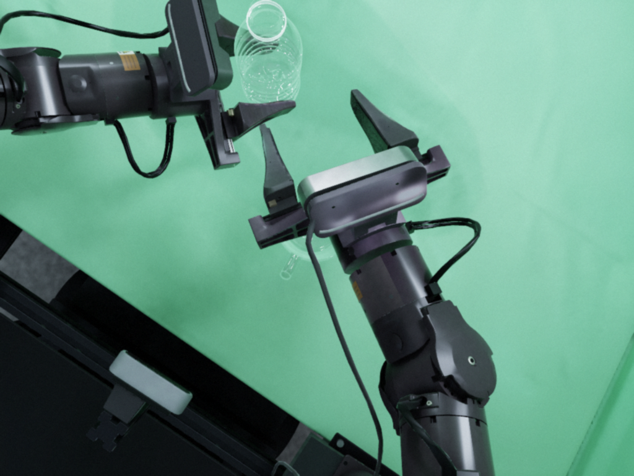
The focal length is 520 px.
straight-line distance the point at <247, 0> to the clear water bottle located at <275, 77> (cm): 27.9
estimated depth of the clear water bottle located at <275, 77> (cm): 44.7
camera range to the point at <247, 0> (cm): 66.5
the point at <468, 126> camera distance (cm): 67.8
